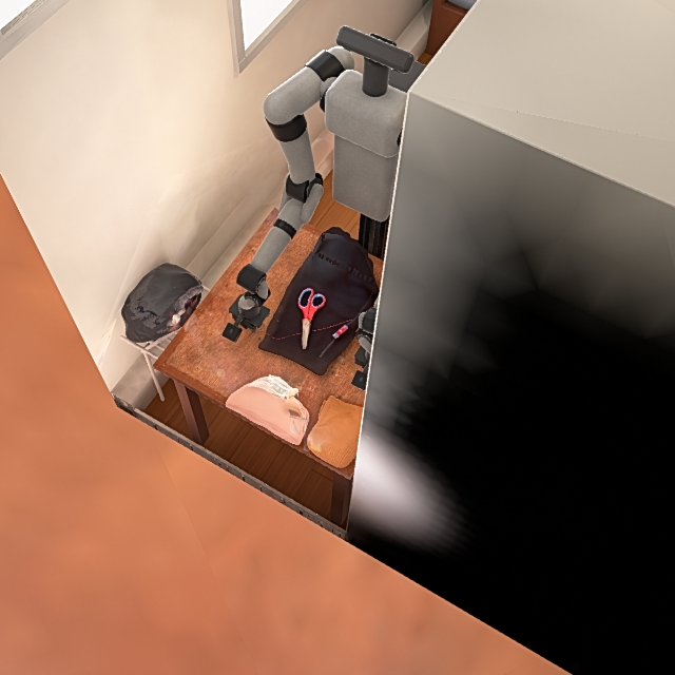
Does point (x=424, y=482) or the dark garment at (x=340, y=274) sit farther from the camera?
The dark garment at (x=340, y=274).
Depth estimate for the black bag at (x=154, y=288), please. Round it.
Roughly 246 centimeters from the viewpoint.
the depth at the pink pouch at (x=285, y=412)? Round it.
The camera is 212 centimeters from the pink pouch at (x=285, y=412).
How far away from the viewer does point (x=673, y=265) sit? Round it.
Point (x=673, y=265) sits about 93 centimeters away.
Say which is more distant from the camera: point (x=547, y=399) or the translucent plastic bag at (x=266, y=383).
Looks like the translucent plastic bag at (x=266, y=383).
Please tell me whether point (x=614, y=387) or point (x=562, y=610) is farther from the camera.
The more distant is point (x=562, y=610).
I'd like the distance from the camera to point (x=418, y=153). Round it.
Maybe 101 centimeters.
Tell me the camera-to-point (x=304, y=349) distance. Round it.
Depth: 229 centimeters.
